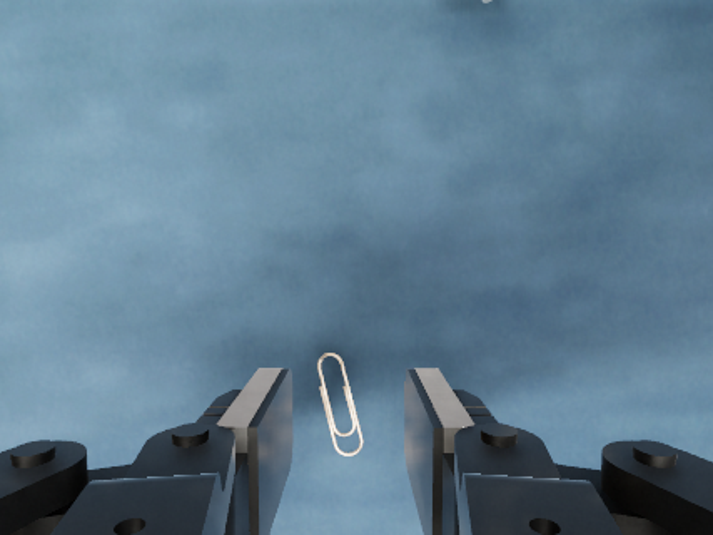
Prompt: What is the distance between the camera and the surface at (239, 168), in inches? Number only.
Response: 5.2

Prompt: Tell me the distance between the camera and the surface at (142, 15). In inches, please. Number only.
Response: 5.1

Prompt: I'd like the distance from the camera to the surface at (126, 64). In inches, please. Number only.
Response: 5.1

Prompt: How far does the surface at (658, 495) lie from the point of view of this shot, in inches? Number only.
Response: 2.4

